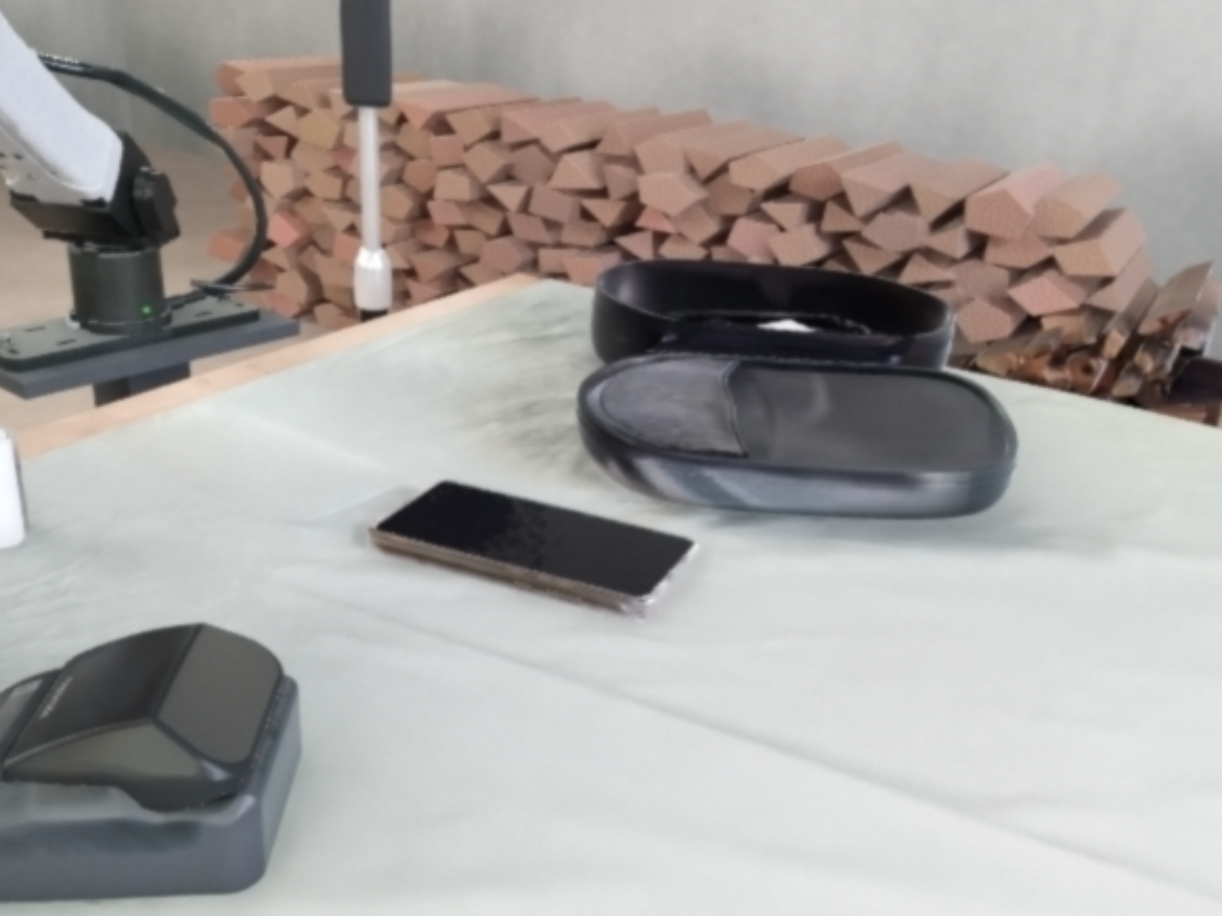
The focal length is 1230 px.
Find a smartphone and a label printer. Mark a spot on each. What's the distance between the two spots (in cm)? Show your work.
Smartphone: pixel (525, 535), depth ~ 67.4 cm
Label printer: pixel (19, 808), depth ~ 40.3 cm
Difference in the image plane ~ 13.8 cm
Depth difference = 67.4 - 40.3 = 27.1 cm
Distance = sqrt(difference in the image plane**2 + depth difference**2) = sqrt(13.8**2 + 27.1**2) = 30.4 cm
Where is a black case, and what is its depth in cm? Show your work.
Pixel: (948, 439)
Edges: (587, 375), (1001, 404)
Apparent size = sqrt((1001 - 587)**2 + (404 - 375)**2) = 415 px
True size ~ 29.6 cm
Distance from the camera = focal length * true size / apparent size = 1230 * 29.6 / 415 = 87.7 cm
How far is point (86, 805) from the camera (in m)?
0.41
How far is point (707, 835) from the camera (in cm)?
48.4
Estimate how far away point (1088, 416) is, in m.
0.99
